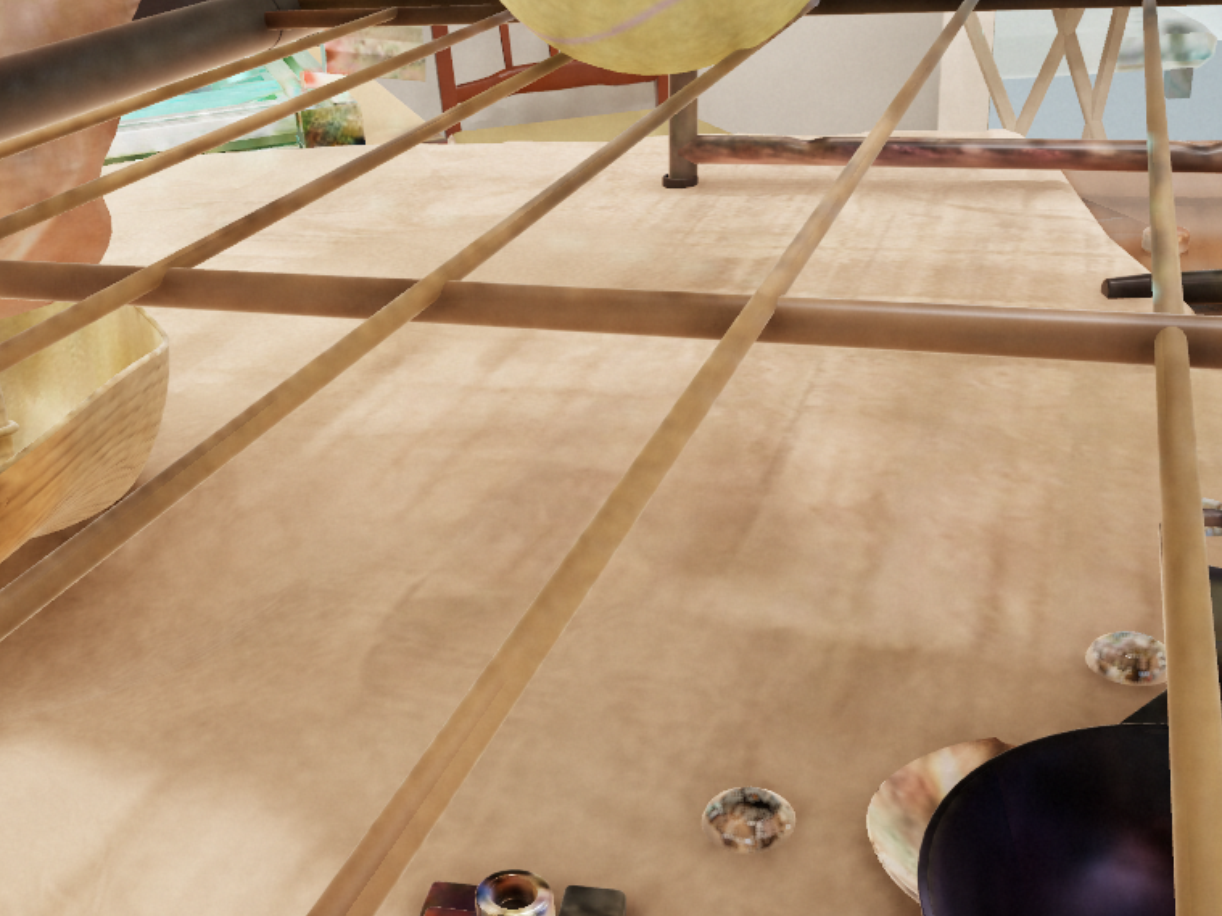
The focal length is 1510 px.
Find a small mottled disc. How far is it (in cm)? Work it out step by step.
Pixel: (741, 813)
Endpoints: (701, 821), (794, 821)
Size in pixels = 794 − 701 = 93 px
Physical size ≈ 1.7 cm
Distance = focal length × physical size / size in pixels = 1510 × 1.7 / 93 = 27.6 cm
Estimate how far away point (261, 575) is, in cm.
39.3
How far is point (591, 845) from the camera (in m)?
0.285
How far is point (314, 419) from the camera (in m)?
0.489
